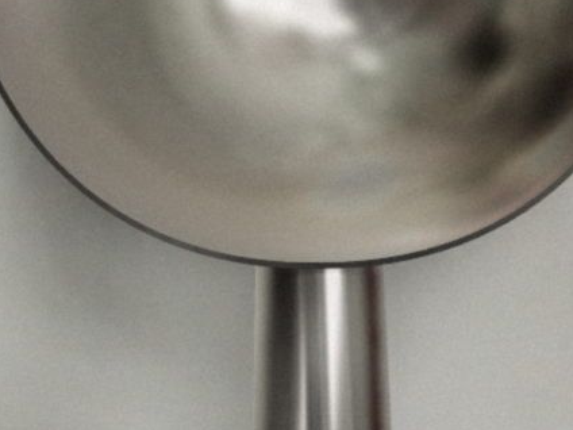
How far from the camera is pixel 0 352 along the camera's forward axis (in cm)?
19.5

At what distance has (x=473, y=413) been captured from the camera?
20.4 cm

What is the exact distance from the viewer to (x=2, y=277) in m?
0.20

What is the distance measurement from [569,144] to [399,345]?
2.52 inches

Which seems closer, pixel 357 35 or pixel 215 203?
pixel 215 203

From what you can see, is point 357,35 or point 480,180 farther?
point 357,35

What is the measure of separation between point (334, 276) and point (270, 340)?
0.037 ft

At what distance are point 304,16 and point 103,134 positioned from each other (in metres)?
0.05

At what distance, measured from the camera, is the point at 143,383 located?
0.649 ft

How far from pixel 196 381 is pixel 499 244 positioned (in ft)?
0.20

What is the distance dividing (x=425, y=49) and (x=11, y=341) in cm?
8.7

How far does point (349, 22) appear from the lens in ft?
0.64

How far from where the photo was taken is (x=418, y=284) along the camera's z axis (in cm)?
20.2

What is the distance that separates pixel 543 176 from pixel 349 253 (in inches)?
1.09

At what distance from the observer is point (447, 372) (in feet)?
0.67

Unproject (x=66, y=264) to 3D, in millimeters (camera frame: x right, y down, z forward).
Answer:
(-38, 9, 195)

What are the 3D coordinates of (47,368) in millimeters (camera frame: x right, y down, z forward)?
(-41, 27, 196)

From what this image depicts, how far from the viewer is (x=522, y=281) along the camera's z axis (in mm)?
203

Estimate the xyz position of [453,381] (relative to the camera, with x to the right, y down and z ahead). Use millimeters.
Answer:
(30, 30, 203)

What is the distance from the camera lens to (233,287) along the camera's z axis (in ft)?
0.65
